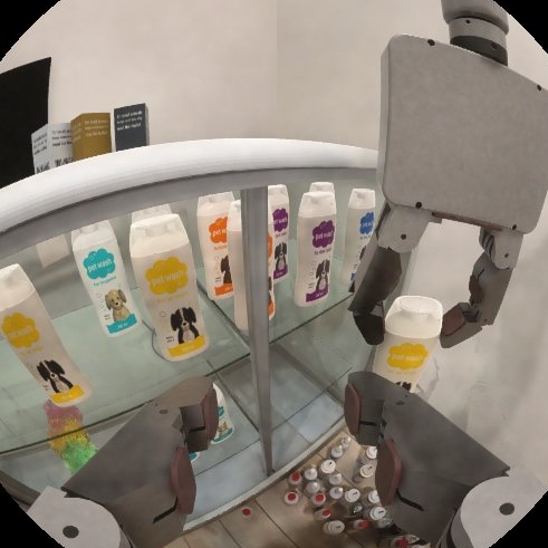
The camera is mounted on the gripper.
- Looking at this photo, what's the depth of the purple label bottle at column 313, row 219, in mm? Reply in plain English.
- The purple label bottle at column 313, row 219 appears at a camera distance of 349 millimeters.
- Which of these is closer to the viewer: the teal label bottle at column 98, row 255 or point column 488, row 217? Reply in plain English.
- Between point column 488, row 217 and the teal label bottle at column 98, row 255, the nearer to the camera turns out to be point column 488, row 217.
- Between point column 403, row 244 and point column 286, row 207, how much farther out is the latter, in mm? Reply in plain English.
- Subtracting the depth of point column 403, row 244 from that of point column 286, row 207 gives 271 millimeters.
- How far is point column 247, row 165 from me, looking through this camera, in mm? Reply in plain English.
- Measured from the camera, point column 247, row 165 is 159 millimeters away.
